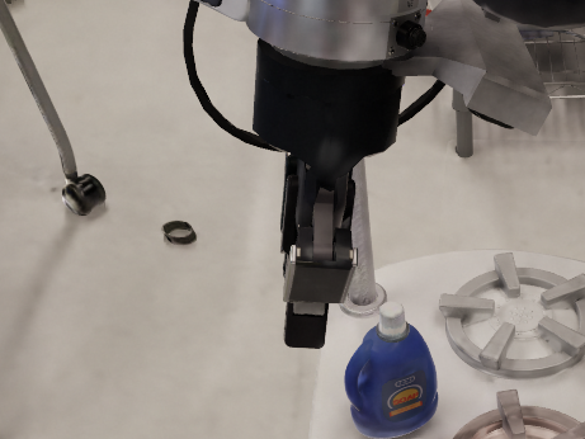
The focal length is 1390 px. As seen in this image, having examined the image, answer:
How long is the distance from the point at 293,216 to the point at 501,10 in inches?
7.53

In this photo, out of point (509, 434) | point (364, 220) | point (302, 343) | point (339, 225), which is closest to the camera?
point (339, 225)

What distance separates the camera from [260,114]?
68.5 centimetres

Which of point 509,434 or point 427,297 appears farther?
point 427,297

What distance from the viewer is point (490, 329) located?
120.8cm

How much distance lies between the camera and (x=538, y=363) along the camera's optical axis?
117.1 centimetres

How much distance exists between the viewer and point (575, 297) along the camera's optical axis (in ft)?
4.01

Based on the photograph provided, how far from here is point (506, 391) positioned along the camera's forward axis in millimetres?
1132

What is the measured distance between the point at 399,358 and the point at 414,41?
47.6cm

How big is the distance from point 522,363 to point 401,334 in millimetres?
148

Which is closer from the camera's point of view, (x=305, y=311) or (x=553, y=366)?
(x=305, y=311)

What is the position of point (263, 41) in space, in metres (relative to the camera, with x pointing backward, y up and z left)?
(-0.686, 0.087, 0.014)

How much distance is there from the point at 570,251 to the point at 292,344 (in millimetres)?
1247

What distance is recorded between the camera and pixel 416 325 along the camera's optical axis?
1.24m

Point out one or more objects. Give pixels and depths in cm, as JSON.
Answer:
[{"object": "blue bottle", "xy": [377, 367], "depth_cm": 108.5}]

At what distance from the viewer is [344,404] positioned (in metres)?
1.17

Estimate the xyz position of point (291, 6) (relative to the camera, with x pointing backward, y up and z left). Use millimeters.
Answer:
(-638, 97, 1)

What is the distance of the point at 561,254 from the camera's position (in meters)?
1.94
